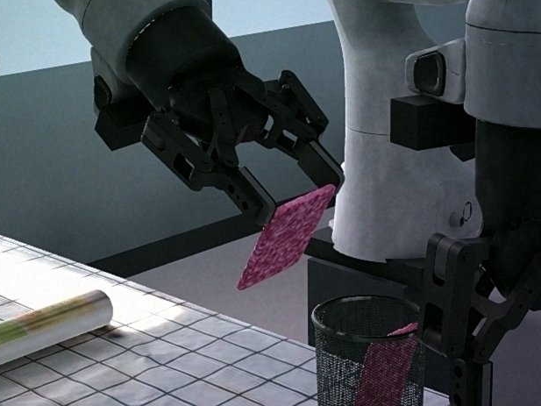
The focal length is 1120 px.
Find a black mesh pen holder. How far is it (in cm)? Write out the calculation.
Position in the image: (395, 338)
Endpoints: (315, 349), (425, 349)
Apparent size = 425 − 315 = 110 px
True size ≈ 8.2 cm
Distance = focal length × true size / apparent size = 1120 × 8.2 / 110 = 83.5 cm
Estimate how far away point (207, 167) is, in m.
0.747
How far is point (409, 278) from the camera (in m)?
1.202
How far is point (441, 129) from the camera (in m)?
0.612
